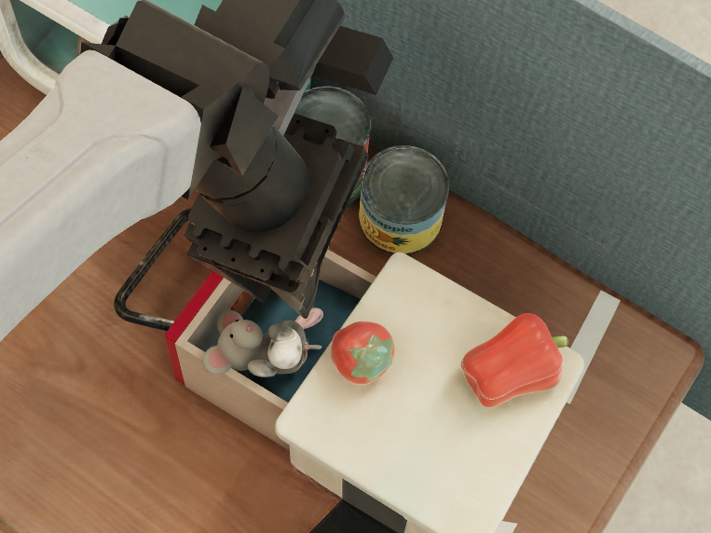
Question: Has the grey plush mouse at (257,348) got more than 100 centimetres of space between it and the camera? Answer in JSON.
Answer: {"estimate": false}

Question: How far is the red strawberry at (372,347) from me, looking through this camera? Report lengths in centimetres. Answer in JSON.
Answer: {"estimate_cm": 79.3}

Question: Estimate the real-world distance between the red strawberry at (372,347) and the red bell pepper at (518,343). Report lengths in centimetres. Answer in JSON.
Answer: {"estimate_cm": 9.0}

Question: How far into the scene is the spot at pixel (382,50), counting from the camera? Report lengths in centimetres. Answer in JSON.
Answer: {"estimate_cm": 74.1}

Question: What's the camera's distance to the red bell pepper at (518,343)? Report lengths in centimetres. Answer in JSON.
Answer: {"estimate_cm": 79.3}

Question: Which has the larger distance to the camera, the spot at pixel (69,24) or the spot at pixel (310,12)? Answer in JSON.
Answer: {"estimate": "spot at pixel (69,24)"}

